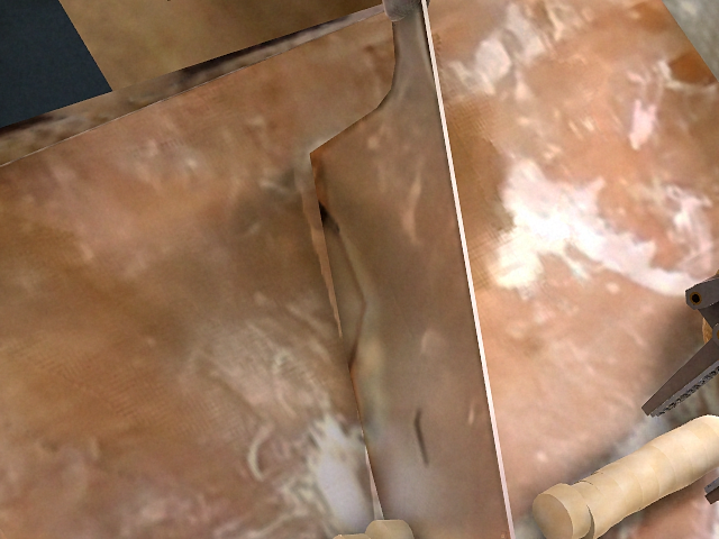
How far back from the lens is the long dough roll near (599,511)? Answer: about 92.8 cm
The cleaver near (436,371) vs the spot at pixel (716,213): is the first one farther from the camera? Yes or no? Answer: no
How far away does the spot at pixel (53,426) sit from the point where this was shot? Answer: about 85.4 cm
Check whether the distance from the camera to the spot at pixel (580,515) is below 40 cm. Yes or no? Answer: no
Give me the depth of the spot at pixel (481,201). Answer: about 100.8 cm
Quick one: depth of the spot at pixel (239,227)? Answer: about 93.9 cm
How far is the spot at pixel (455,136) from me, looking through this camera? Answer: about 101.9 cm
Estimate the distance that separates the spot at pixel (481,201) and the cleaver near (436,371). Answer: about 15.5 cm
